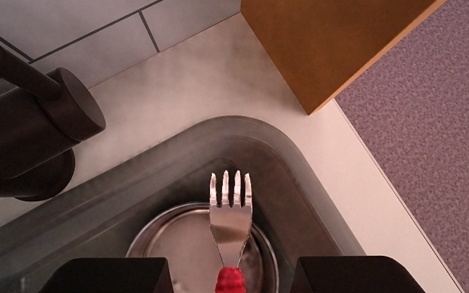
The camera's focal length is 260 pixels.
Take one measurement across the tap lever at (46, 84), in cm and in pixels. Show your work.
True size ~ 4.1 cm
Edges: (2, 46), (101, 131)
Size in the image = sqrt((101 - 2)**2 + (131 - 46)**2) = 130 px
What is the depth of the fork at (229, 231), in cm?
15.6
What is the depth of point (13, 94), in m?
0.09
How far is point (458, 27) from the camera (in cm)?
89.5
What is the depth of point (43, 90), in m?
0.09
